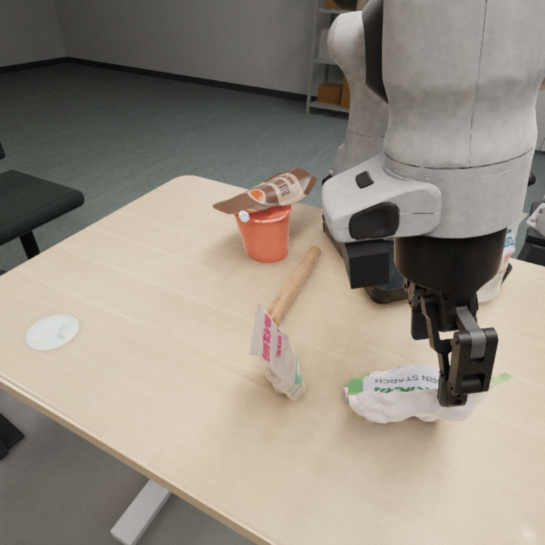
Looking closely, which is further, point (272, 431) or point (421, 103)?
point (272, 431)

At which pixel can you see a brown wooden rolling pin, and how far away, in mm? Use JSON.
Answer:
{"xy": [278, 306], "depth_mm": 640}

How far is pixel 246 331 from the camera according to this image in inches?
24.89

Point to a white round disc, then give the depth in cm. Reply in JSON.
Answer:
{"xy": [57, 328], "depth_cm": 61.8}

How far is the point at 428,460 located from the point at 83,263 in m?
0.663

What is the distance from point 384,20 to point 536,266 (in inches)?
30.15

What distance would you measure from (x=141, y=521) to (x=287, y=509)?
0.826 metres

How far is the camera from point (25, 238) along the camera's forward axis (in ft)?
5.057

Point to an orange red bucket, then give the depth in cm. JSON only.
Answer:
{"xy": [265, 238], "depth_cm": 73.5}

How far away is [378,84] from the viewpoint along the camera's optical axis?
270 mm

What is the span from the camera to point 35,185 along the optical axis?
1.597 m

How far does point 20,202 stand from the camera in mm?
1479

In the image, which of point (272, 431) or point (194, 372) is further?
point (194, 372)

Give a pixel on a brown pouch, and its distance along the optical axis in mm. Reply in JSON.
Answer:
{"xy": [275, 195], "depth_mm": 731}

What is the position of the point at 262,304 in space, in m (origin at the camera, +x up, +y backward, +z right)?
(-0.054, -0.685, -0.016)

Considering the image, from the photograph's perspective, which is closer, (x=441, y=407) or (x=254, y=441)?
(x=441, y=407)

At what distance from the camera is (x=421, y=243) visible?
0.874 ft

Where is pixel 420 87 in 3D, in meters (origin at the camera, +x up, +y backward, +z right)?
(0.097, -0.209, 0.078)

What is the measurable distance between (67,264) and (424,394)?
668 millimetres

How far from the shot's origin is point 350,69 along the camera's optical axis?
89.7 cm

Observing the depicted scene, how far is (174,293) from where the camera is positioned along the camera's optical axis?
699 mm
